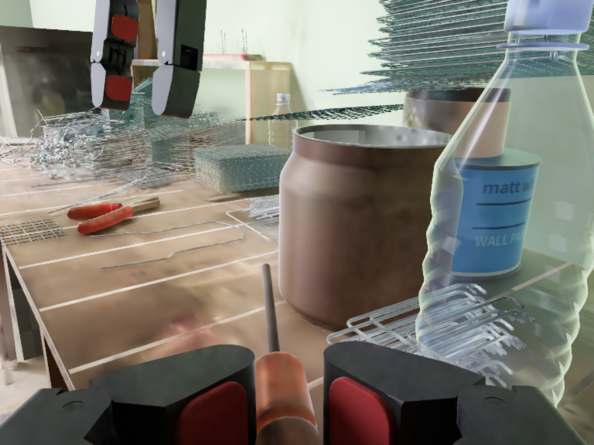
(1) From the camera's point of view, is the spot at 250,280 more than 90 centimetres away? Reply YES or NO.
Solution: NO
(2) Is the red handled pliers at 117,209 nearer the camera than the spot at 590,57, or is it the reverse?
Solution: It looks like the spot at 590,57 is nearer.
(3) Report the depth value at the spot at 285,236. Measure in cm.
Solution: Estimated at 35.3 centimetres.
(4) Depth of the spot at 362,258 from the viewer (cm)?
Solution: 31.3 centimetres.
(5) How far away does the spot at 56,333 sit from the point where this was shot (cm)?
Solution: About 32.4 centimetres.
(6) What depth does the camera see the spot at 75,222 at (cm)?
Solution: Somewhere near 54.8 centimetres.
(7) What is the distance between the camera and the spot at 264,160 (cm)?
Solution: Its depth is about 71.5 centimetres.
